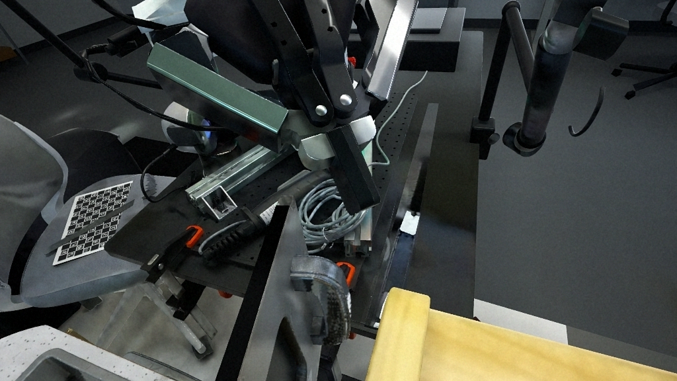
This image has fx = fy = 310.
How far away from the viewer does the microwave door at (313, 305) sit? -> 261 mm.
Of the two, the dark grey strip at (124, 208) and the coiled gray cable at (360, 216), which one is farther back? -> The farther one is the dark grey strip.
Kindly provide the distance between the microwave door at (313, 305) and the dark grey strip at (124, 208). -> ~976 mm
